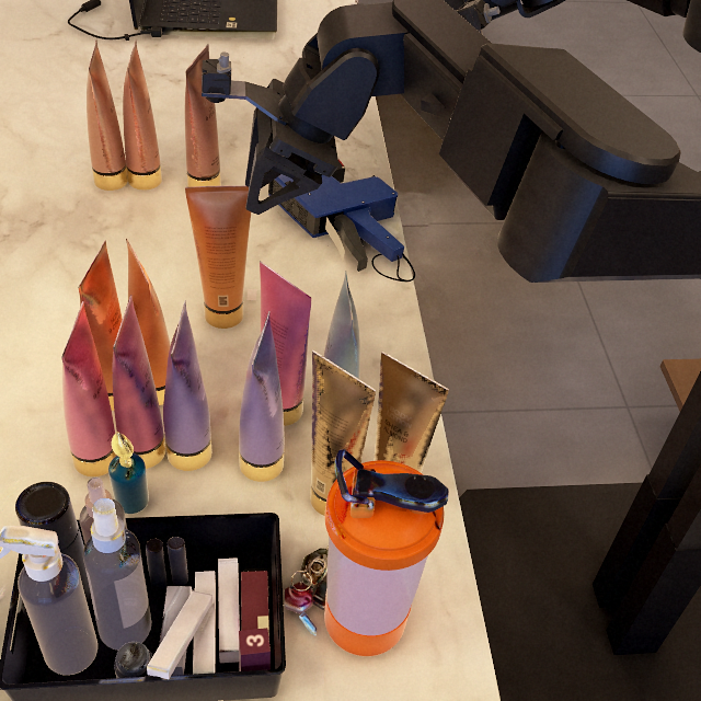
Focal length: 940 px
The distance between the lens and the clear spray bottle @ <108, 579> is 760 mm.
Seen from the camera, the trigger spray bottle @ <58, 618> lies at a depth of 753 mm.
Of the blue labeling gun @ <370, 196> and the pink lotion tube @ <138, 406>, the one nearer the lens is the pink lotion tube.
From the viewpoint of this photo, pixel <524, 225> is 633 mm away.
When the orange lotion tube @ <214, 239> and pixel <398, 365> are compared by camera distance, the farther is the orange lotion tube @ <214, 239>.
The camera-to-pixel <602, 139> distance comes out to 590 mm.
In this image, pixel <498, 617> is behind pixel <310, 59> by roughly 894 mm.
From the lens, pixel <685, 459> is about 1431 mm away.
